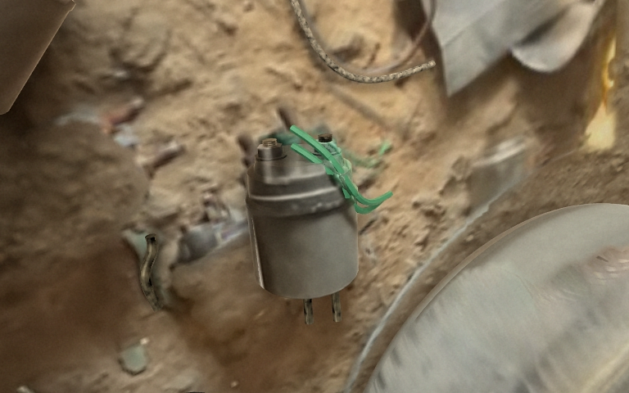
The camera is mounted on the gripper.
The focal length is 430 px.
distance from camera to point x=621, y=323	23.8 cm
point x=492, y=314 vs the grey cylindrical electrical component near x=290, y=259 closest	the grey cylindrical electrical component near x=290, y=259
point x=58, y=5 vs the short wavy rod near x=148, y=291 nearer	point x=58, y=5
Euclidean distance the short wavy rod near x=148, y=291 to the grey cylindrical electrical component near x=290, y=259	8.7 cm
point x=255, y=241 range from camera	22.5 cm
